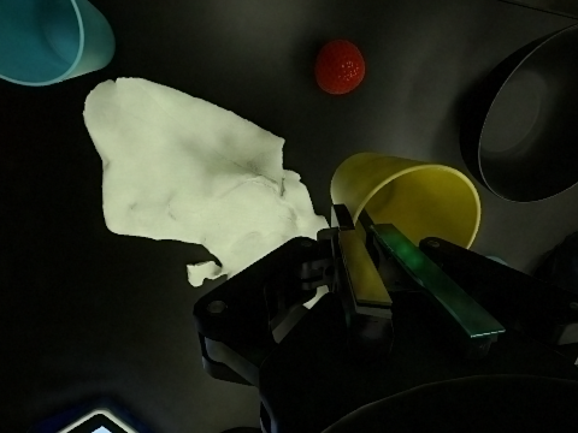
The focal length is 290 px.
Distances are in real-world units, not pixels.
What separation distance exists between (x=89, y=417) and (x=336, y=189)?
0.489m

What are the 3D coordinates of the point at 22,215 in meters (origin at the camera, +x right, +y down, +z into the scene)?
(-0.290, -0.001, 0.317)

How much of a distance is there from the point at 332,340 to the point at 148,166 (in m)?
0.270

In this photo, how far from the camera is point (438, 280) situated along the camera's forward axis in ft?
0.287

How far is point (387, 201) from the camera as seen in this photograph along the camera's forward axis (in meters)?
0.237

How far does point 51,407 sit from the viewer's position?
17.56 inches

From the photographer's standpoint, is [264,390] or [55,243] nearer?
[264,390]

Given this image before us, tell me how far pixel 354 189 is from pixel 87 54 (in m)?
0.206

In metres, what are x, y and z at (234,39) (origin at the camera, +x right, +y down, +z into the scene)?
(-0.051, -0.169, 0.272)

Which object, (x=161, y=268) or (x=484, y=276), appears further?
(x=161, y=268)

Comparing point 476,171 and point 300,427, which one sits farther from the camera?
point 476,171

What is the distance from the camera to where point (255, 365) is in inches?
3.10

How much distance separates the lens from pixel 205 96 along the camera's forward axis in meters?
0.290

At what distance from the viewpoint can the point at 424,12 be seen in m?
0.283

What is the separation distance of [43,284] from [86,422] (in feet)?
0.719

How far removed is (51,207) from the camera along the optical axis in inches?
12.47

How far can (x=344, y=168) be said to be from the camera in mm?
204
